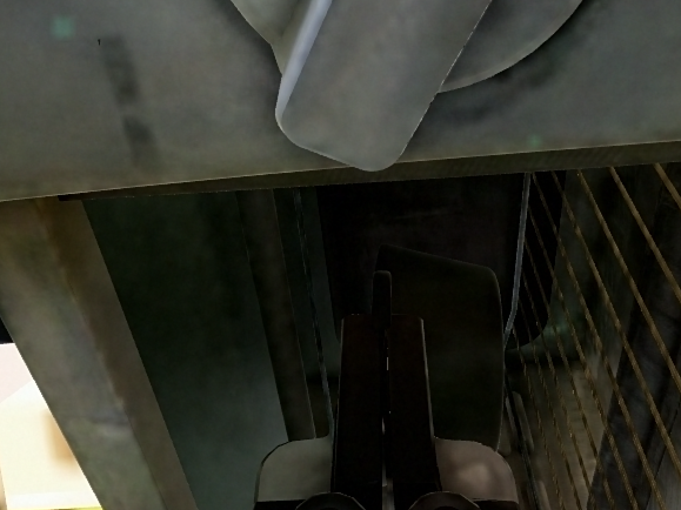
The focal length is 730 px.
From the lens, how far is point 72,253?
0.349 ft

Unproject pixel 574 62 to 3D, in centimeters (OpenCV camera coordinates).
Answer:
(2.5, -2.0, 7.7)

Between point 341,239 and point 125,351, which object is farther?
point 341,239

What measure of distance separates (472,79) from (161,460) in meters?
0.100

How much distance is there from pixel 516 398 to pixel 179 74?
35.5cm

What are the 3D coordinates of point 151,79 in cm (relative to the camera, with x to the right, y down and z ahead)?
(-2.0, -1.8, 7.8)

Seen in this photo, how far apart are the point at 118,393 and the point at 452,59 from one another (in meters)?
0.085

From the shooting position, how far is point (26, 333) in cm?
11.0

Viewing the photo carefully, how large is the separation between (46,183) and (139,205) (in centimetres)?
7.3

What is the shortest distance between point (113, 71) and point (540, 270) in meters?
0.350

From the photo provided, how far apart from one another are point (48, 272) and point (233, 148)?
0.124 ft

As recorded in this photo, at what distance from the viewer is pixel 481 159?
3.96 inches

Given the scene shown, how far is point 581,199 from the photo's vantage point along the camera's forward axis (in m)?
0.355

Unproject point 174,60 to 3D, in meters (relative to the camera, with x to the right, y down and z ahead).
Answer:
(-0.017, -0.020, 0.077)

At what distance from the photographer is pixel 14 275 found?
4.06 inches

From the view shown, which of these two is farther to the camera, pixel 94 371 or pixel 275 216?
pixel 275 216

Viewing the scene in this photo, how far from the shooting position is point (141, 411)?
13.1 centimetres

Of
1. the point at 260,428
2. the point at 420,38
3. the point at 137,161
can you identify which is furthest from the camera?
the point at 260,428

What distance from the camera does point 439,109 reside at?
80 millimetres

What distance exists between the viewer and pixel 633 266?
0.327m

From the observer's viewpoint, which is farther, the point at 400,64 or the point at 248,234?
the point at 248,234

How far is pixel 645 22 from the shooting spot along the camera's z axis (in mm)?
74

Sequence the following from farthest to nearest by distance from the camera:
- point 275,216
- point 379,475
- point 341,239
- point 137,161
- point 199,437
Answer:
point 341,239, point 275,216, point 199,437, point 379,475, point 137,161
